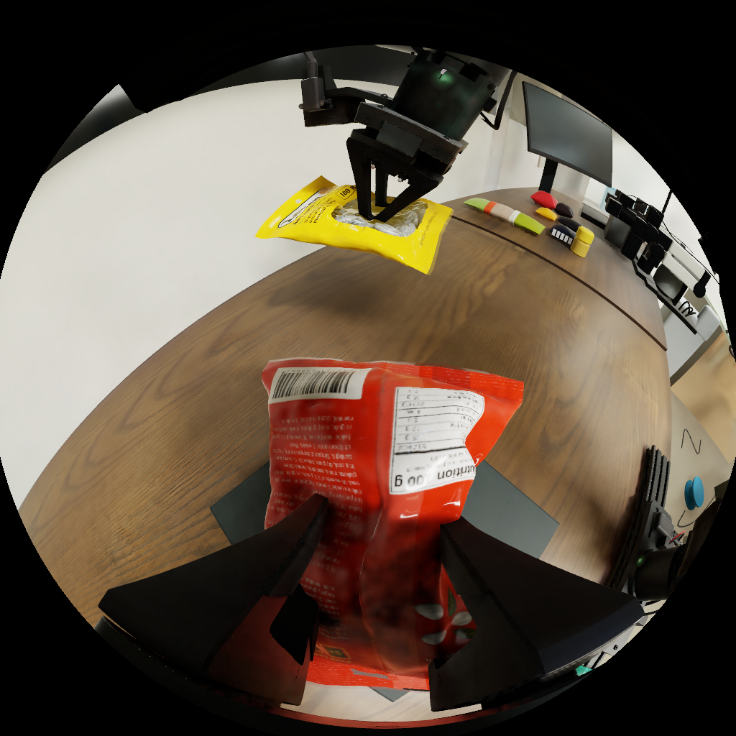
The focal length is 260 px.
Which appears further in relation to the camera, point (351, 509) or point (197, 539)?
point (197, 539)

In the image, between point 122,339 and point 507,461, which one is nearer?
point 507,461

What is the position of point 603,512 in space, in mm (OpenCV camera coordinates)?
(294, 181, 194)

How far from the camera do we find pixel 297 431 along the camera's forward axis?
0.084 m

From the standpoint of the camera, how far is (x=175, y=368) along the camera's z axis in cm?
33.9

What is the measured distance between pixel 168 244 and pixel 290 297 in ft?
0.837

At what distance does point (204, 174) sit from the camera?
11.65 inches

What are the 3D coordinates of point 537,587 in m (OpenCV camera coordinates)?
(0.027, 0.035, 0.025)

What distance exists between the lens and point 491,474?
16.9cm

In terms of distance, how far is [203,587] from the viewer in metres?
0.025

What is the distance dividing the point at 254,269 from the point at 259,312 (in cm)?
16.9

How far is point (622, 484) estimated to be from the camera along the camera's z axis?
208 mm

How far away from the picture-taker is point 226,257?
0.435m

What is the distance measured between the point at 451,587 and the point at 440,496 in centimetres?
3.0

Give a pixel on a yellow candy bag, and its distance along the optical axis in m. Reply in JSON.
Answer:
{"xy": [331, 214], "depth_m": 0.188}

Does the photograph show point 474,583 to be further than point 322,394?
No

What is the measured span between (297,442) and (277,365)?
41 mm

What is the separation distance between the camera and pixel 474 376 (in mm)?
95
